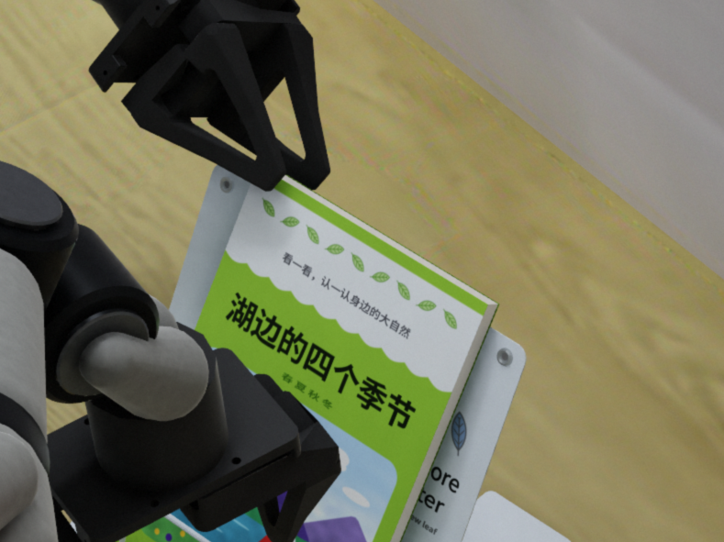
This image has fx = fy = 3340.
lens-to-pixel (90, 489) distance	140 centimeters
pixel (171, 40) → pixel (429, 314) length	20 centimeters
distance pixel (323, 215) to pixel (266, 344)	7 centimeters
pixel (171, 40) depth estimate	164 centimeters
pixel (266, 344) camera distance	162 centimeters
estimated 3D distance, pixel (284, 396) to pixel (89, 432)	9 centimeters
